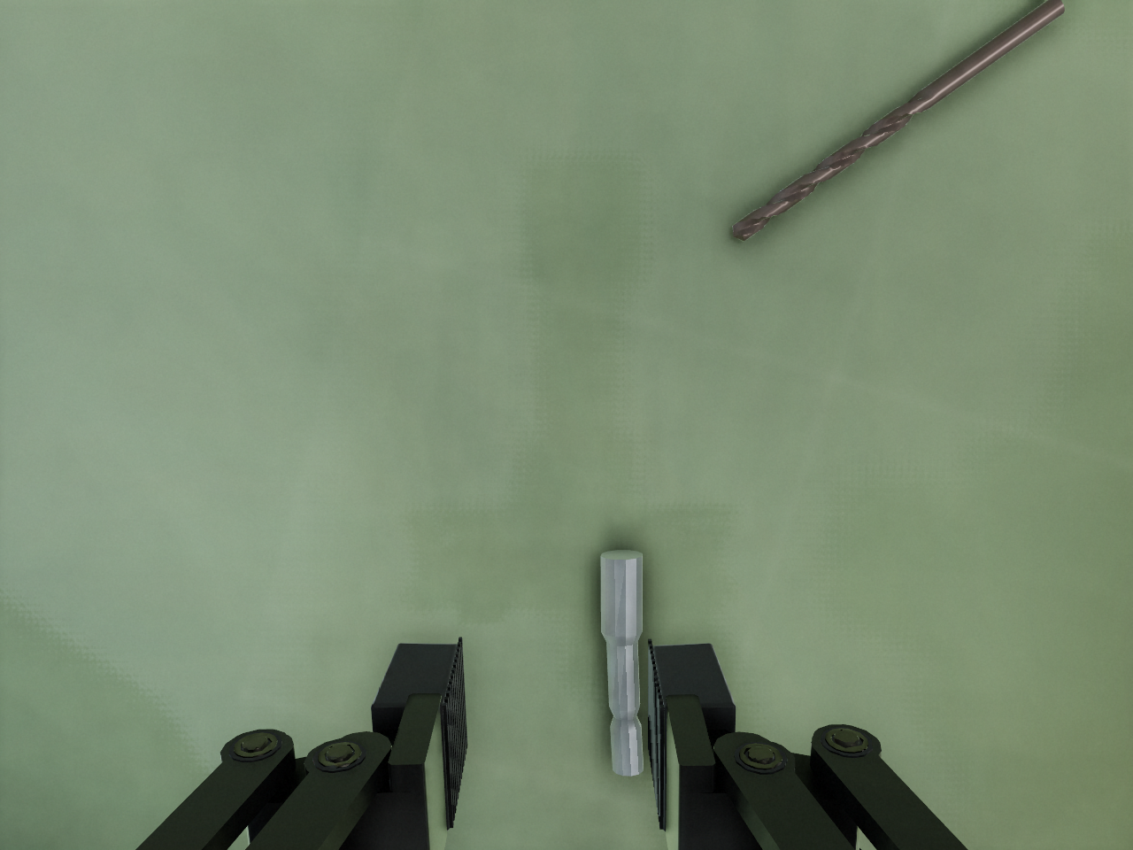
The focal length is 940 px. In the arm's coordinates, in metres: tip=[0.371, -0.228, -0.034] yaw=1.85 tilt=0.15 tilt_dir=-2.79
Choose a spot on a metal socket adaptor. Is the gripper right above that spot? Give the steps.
Metal socket adaptor: at (621, 606)
Going straight down, the gripper lands at: (560, 624)
Offset right in the image ≈ 0.010 m
Offset up in the image ≈ 0.005 m
Image right, in the arm's axes = (cos(yaw), sin(yaw)) = (cos(1.85), sin(1.85)) = (-0.276, 0.961)
Image up, in the arm's axes = (-sin(yaw), cos(yaw)) = (-0.961, -0.276)
Move = offset right · image right + offset up · image up = 0.010 · (-0.276, 0.961) + 0.005 · (-0.961, -0.276) = (-0.008, 0.008) m
Target = tip + move = (0.371, -0.228) + (-0.008, 0.008) = (0.363, -0.220) m
Length of the move = √((-0.008)² + 0.008²) = 0.011 m
Lined up (within 0.02 m)? 0.011 < 0.02, so yes
